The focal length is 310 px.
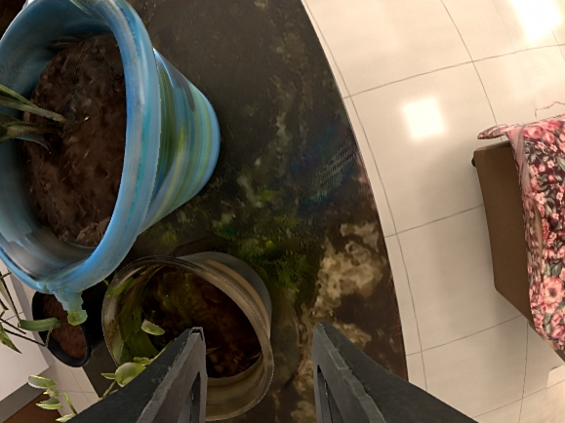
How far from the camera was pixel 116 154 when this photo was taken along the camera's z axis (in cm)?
13.3

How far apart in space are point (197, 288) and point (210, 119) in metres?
0.108

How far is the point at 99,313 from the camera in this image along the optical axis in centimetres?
22.2

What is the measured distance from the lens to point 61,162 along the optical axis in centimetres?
13.9

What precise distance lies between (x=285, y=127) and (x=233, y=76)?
0.175 feet

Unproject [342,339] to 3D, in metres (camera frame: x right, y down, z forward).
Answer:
(0.016, 0.033, 0.076)

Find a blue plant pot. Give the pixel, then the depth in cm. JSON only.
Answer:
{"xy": [49, 193], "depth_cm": 14.0}

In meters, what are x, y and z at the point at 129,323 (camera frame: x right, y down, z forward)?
(-0.107, 0.077, 0.190)

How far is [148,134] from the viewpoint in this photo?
9.1 cm

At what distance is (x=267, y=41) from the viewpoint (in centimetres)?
19.9

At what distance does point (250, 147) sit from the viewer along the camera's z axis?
211 mm

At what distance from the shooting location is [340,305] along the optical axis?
0.702 ft

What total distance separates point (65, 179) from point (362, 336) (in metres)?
0.221

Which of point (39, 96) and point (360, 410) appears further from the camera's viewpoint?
point (39, 96)

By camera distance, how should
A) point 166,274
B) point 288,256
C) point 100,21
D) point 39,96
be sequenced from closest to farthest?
point 100,21 → point 39,96 → point 166,274 → point 288,256

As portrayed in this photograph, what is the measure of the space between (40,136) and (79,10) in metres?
0.065

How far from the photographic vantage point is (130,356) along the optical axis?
0.605 ft

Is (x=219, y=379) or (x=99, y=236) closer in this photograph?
(x=99, y=236)

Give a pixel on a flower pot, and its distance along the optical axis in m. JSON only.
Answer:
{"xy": [61, 334], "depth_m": 0.216}
